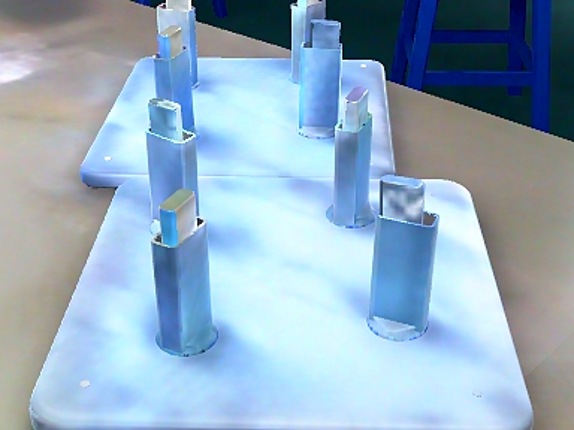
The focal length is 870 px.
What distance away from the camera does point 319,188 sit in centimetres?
35.8

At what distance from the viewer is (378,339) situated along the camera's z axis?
0.903 feet

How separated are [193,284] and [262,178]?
111mm

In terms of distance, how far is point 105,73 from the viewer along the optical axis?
49.7 centimetres

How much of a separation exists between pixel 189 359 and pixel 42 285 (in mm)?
82

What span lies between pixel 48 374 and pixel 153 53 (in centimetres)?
30.1

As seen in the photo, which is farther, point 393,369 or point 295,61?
point 295,61

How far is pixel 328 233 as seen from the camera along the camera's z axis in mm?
329

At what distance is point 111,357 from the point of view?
0.268 m

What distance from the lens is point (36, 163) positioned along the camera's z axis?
0.403m

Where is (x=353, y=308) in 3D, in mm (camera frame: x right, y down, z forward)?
(22, 31, 289)

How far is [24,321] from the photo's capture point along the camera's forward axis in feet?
0.992

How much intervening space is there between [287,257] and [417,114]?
163 mm

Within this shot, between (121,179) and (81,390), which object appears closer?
(81,390)

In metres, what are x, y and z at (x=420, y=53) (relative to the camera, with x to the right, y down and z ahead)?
(0.300, -0.364, 1.950)

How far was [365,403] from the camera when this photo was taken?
0.823 ft

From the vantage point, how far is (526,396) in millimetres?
254

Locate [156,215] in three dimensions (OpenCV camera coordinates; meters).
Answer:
(-0.050, 0.000, 0.330)

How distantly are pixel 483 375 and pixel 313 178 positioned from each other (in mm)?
132

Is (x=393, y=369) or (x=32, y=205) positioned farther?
(x=32, y=205)

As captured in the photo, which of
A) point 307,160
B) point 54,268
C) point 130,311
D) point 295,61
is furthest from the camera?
point 295,61

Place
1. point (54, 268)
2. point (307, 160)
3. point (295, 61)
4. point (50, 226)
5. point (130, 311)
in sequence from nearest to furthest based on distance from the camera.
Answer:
1. point (130, 311)
2. point (54, 268)
3. point (50, 226)
4. point (307, 160)
5. point (295, 61)

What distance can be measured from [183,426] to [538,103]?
1.874 meters
